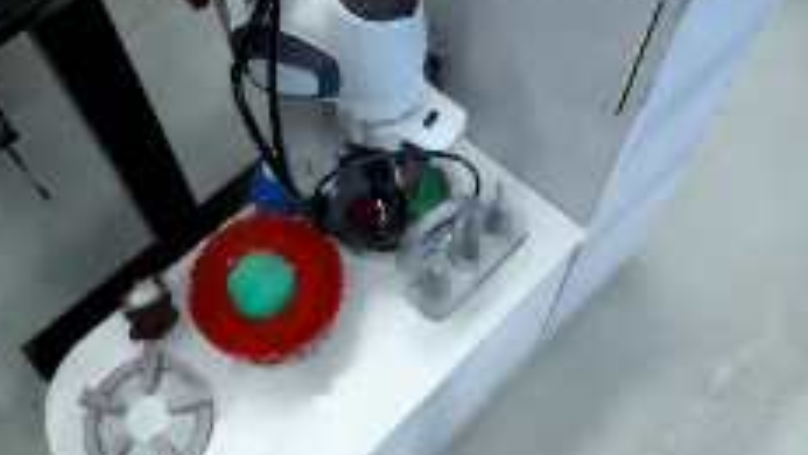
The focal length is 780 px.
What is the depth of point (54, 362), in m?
1.209
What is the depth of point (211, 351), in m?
0.831
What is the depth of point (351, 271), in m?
0.870
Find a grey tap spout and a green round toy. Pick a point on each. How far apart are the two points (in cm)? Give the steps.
Grey tap spout: at (473, 225), depth ≈ 77.2 cm
Green round toy: at (264, 278), depth ≈ 78.3 cm
Difference in the image plane ≈ 21.5 cm
Depth difference = 78.3 - 77.2 = 1.1 cm
Total distance = sqrt(difference in the image plane^2 + depth difference^2) = sqrt(21.5^2 + 1.1^2) = 21.5 cm
